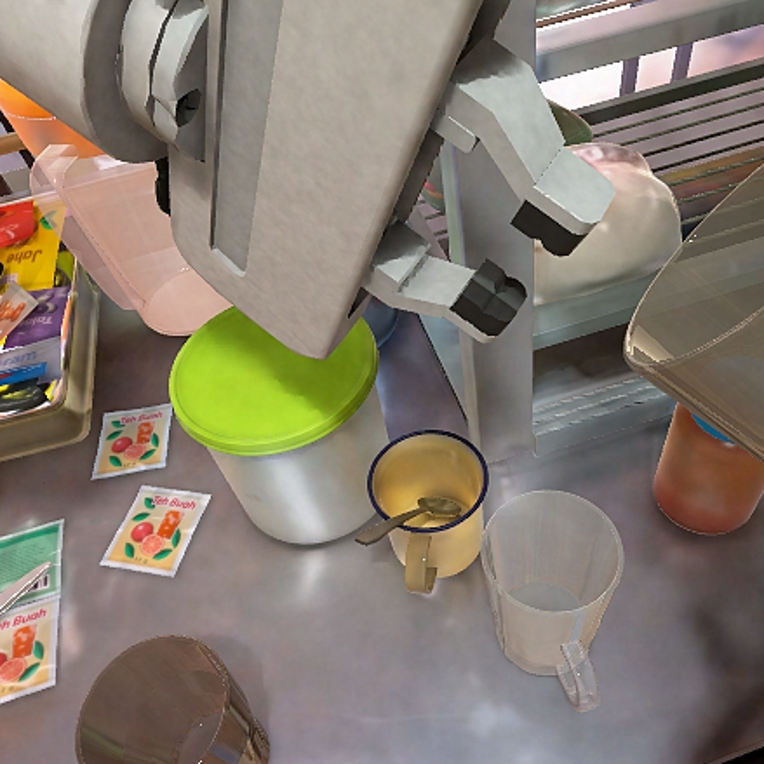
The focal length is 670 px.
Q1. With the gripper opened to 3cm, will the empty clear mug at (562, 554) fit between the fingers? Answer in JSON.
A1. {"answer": false}

